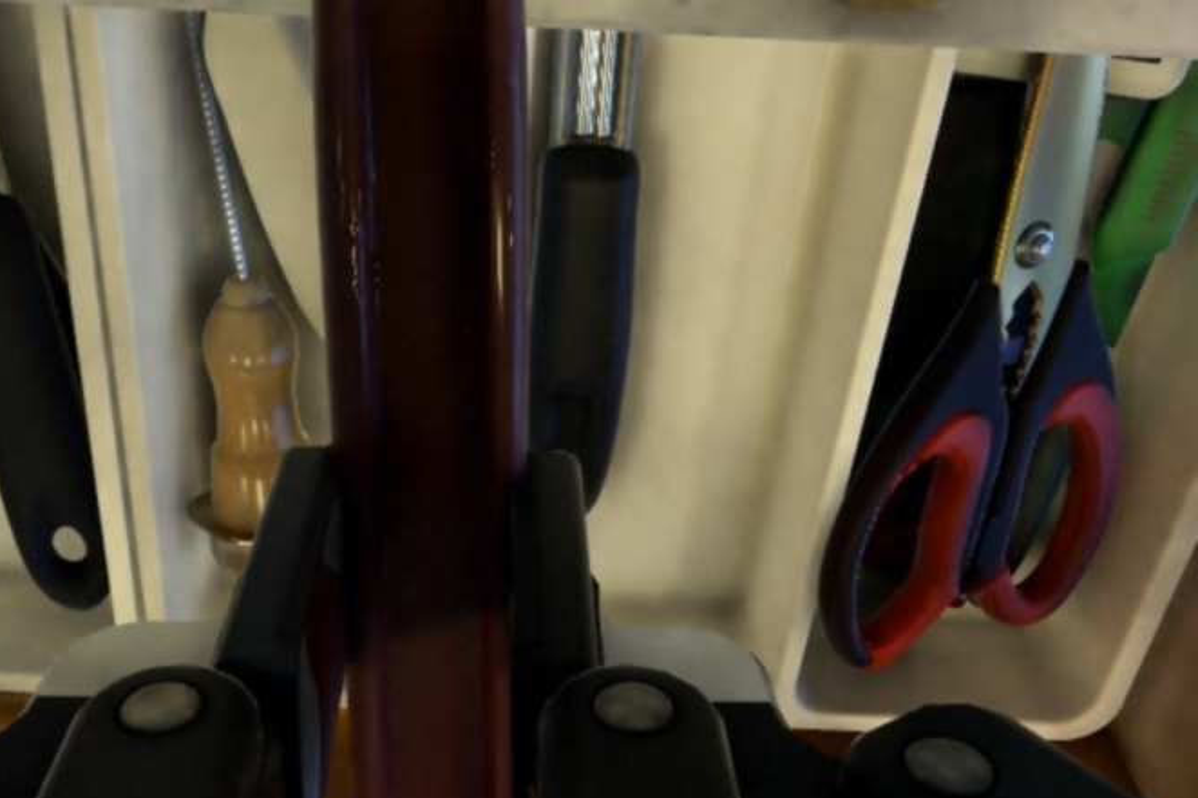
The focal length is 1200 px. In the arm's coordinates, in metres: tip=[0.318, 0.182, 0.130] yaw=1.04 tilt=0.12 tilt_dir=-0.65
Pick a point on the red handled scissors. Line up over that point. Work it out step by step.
Red handled scissors: pixel (1054, 319)
Going straight down, the gripper lands at: (484, 49)
Gap right in the picture: about 0.144 m
Gap up in the picture: about -0.062 m
Picture right, in the arm's axes = (cos(yaw), sin(yaw)) = (cos(1.04), sin(1.04)) = (0.506, 0.862)
Picture up, in the arm's axes = (-sin(yaw), cos(yaw)) = (-0.862, 0.506)
Move = gap right * picture right + gap up * picture up = 0.144 * (0.506, 0.862) + (-0.062) * (-0.862, 0.506) = (0.126, 0.093) m
Target = tip + move = (0.318, 0.182) + (0.126, 0.093) = (0.444, 0.275) m
Distance to move = sqrt(0.126^2 + 0.093^2) = 0.157 m
Lined up already (within 0.02 m)? 0.157 >= 0.02, so no
